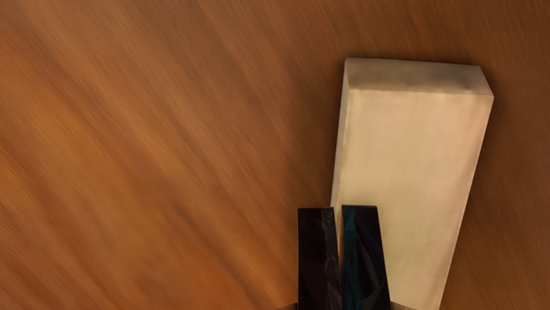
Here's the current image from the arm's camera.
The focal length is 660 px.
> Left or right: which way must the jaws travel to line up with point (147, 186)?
left
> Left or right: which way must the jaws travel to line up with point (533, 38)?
right
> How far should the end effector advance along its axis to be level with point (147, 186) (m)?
0.030 m
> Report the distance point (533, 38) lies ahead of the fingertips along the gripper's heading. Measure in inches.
1.2 in
